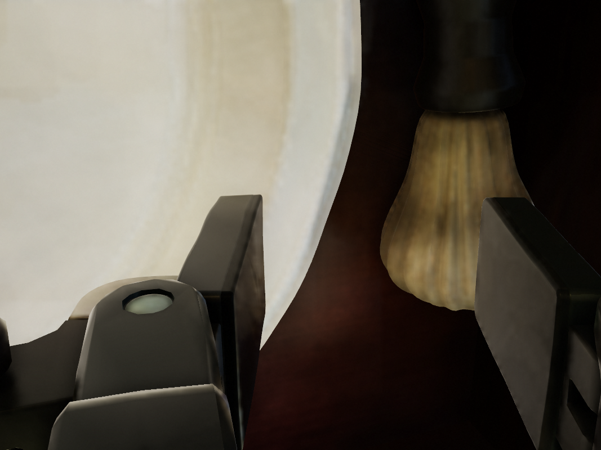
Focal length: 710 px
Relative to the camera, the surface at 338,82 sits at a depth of 0.164 meters.
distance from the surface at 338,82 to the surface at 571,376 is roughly 0.102 meters
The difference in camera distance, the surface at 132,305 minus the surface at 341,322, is -0.179 meters.
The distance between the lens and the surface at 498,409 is 0.269 meters.
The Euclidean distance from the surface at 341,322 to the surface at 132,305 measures 0.184 meters.
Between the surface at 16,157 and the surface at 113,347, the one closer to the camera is the surface at 113,347.
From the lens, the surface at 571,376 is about 0.078 meters away.
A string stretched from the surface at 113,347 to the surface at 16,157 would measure 0.117 meters.
